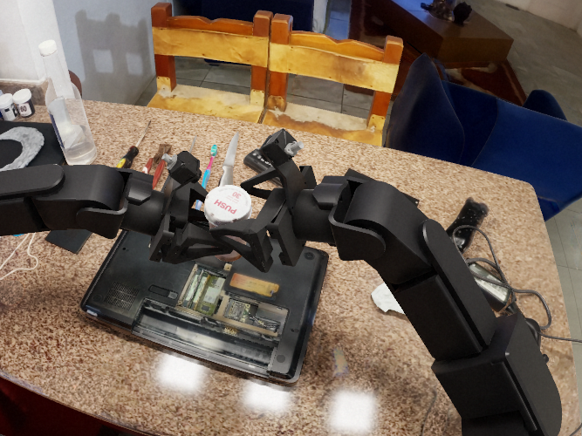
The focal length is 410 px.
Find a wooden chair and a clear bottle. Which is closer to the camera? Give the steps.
Wooden chair: at (339, 68), depth ≈ 111.4 cm
Clear bottle: at (61, 94), depth ≈ 64.8 cm
Compare the depths: 64.8 < 111.4
Closer: clear bottle
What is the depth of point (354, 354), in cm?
57.2
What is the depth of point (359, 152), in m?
0.857
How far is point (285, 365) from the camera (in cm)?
52.3
